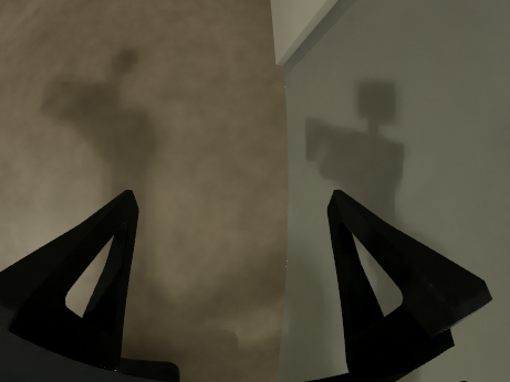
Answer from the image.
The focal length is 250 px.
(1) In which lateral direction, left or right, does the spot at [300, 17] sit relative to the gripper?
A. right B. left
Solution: A
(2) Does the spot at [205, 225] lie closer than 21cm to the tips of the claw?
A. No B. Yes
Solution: A
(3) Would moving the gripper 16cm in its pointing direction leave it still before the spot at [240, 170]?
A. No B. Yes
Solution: B
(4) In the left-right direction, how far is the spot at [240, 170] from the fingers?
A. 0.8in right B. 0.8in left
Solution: A
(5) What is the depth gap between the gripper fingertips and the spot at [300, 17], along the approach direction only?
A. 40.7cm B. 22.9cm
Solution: A
